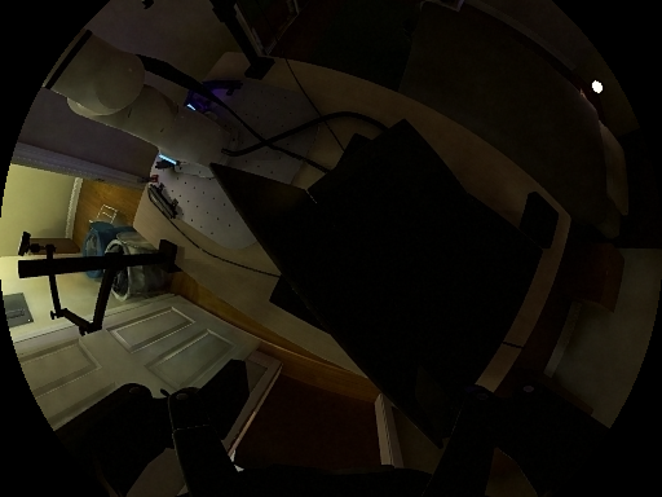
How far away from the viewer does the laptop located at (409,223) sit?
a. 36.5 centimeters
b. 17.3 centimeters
a
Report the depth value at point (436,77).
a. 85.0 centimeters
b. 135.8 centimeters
a
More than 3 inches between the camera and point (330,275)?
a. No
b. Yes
b
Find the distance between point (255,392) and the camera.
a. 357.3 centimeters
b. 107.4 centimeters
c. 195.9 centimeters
b
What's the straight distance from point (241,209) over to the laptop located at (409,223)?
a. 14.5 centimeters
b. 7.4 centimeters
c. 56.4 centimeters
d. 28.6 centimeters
d
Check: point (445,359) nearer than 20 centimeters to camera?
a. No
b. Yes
a
